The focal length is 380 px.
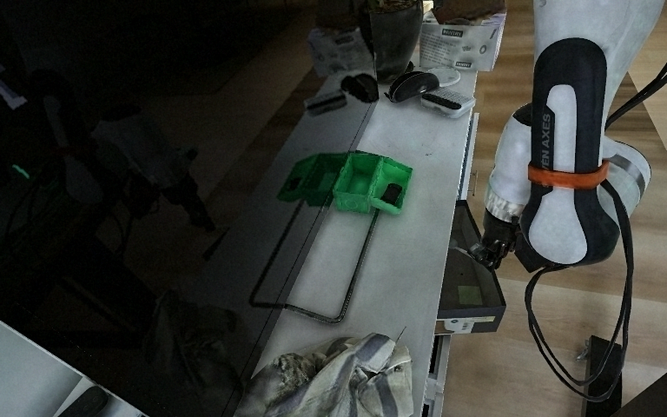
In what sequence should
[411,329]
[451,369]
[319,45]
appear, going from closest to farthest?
[411,329] < [319,45] < [451,369]

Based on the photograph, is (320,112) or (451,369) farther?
(451,369)

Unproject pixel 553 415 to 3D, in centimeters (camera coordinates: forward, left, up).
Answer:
(102.9, -60.4, -56.8)

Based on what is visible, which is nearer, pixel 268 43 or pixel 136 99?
pixel 136 99

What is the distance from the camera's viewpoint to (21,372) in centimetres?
49.0

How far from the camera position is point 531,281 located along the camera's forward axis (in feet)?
1.718

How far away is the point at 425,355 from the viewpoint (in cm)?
60.0

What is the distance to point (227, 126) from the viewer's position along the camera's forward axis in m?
0.466

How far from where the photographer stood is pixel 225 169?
46.9 centimetres

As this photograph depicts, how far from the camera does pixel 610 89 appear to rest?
342 mm

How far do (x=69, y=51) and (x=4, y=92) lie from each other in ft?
0.188

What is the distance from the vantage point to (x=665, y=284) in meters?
1.241

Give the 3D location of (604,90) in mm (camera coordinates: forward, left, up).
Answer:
(339, -244, 106)

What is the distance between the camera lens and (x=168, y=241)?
1.288 ft

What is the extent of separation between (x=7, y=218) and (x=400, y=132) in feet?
2.984

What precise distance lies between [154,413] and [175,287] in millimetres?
131

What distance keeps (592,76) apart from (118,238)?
446 mm
